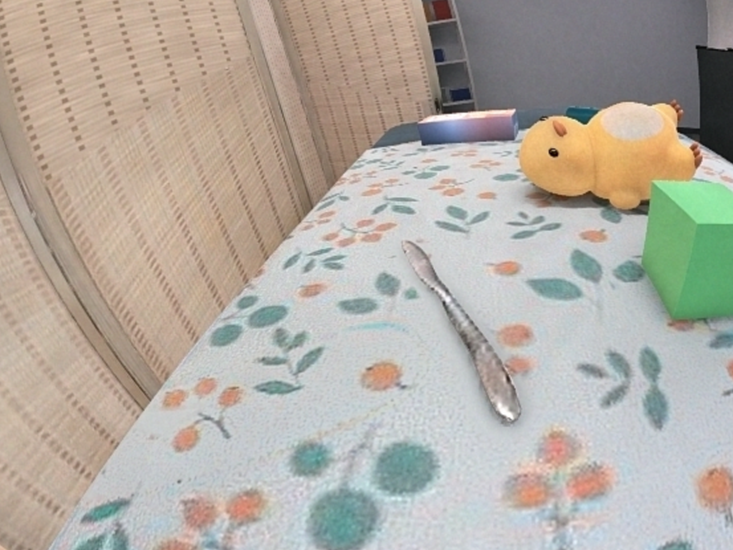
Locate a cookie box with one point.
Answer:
(475, 126)

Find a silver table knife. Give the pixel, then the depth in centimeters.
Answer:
(499, 387), 16.9 centimeters

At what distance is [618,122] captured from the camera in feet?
0.895

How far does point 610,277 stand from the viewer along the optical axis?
226 mm

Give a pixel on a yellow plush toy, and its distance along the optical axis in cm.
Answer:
[630, 142], 26.4 cm

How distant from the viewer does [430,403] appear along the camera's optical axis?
0.180 meters

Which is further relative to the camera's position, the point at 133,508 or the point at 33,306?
the point at 33,306

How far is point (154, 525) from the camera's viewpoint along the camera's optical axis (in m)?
0.133

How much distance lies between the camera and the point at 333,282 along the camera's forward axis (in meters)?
0.313

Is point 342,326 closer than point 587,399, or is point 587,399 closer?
point 587,399

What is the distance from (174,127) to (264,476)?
1.929 feet

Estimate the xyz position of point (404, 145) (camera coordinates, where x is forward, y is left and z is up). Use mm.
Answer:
(763, -90, 295)

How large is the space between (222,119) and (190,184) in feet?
0.487

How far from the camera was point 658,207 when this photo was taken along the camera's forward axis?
0.187 m

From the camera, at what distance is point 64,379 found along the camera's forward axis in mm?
333

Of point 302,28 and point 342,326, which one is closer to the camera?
point 342,326

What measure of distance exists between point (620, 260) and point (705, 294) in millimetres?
89

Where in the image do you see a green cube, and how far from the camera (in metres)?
[711,236], 0.136 metres

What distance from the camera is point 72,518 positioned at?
0.130m

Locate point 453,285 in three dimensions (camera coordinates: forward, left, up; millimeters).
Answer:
(268, -68, -8)

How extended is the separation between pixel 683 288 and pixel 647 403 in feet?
0.265
